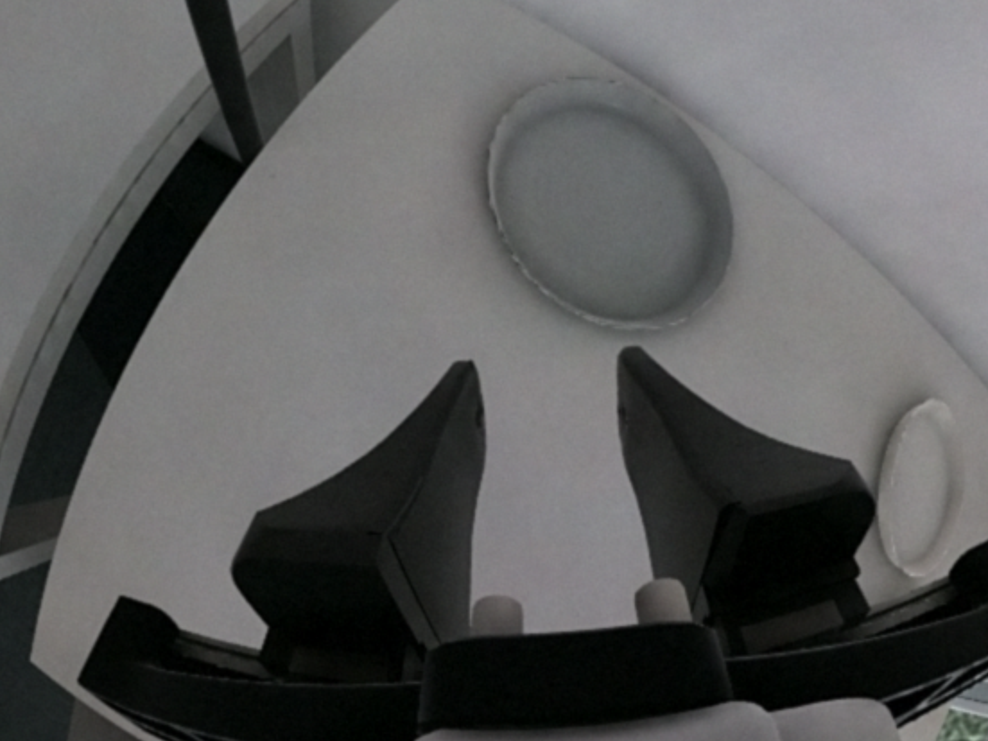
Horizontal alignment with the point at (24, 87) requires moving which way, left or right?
left
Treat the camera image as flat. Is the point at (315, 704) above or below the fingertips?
below
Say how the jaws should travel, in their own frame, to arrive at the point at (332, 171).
left: 0.124 m, then up: 0.026 m, then forward: 0.191 m
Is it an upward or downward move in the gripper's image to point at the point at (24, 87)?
up
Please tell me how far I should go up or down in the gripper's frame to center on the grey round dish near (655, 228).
down: 0.025 m
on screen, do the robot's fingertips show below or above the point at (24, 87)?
below
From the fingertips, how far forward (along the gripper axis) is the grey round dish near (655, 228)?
approx. 0.229 m
